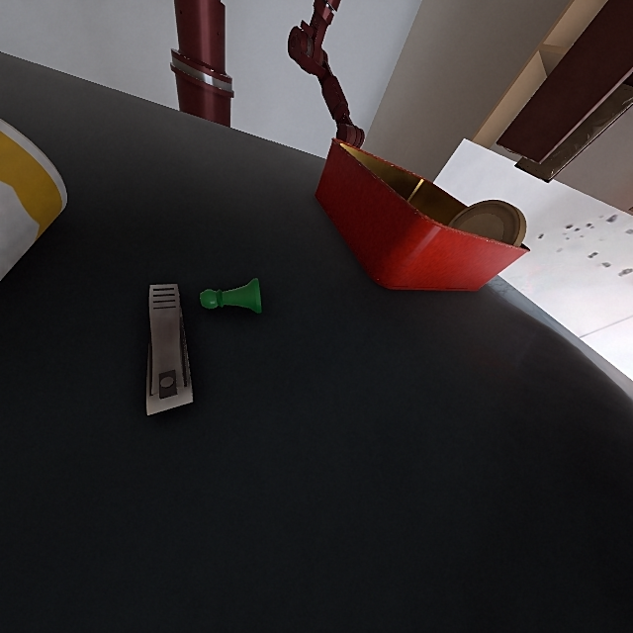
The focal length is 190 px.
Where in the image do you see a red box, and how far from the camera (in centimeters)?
(407,256), 13.8 centimeters

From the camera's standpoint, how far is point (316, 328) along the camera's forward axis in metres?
0.107

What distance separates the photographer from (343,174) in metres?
0.186

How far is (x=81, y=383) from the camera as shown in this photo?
0.198 feet

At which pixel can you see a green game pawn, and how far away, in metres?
[251, 301], 0.089 metres

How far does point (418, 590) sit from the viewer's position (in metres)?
0.056

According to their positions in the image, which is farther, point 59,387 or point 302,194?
point 302,194

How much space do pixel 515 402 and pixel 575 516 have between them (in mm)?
55

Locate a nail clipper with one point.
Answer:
(171,361)

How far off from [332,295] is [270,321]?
50 mm

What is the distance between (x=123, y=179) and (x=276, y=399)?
179 mm

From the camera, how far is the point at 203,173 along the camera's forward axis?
176 mm

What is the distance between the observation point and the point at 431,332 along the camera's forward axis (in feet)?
0.472

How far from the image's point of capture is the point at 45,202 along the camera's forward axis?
7.4 centimetres

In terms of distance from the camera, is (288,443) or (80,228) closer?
(288,443)

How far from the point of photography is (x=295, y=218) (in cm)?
18.4

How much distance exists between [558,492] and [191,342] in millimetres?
168

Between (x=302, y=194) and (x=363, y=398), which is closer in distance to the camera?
(x=363, y=398)

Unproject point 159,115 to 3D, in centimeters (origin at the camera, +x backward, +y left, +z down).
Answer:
(-23.0, 18.7, -24.1)

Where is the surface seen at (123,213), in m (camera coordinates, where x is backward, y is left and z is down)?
(-0.111, 0.112, -0.060)
